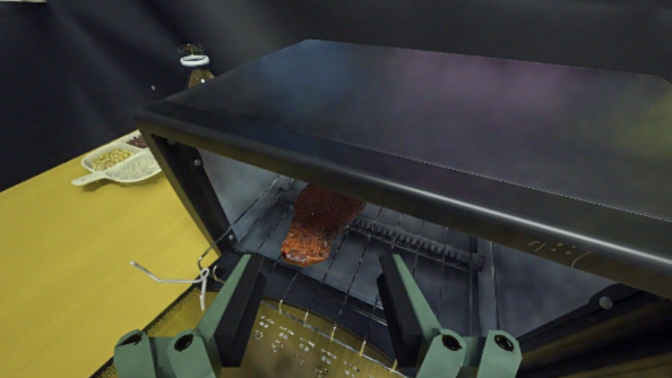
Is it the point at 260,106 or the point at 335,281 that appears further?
the point at 335,281

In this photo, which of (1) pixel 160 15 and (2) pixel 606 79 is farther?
(1) pixel 160 15

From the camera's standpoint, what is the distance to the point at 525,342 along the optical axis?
144 mm

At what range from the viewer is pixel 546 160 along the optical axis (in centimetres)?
10.5

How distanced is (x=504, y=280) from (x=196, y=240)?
33.8 centimetres

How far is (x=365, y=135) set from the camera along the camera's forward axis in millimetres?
119

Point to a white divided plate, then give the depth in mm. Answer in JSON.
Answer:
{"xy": [147, 179], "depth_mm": 359}

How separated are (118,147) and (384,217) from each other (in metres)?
0.517

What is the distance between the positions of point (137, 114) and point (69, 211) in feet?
1.113

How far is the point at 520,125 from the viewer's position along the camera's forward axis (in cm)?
12.8

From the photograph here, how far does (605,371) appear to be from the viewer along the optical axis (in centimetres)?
11.1

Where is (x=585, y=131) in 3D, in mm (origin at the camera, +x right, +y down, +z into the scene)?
(130, -30, 124)

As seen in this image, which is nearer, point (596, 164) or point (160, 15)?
point (596, 164)

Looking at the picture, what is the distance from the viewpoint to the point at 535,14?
0.423 metres

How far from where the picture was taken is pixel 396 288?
115mm

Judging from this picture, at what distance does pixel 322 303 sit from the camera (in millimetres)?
207

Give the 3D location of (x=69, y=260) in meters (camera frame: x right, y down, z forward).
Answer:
(-0.325, 0.088, 0.265)

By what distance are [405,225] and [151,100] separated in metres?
0.961
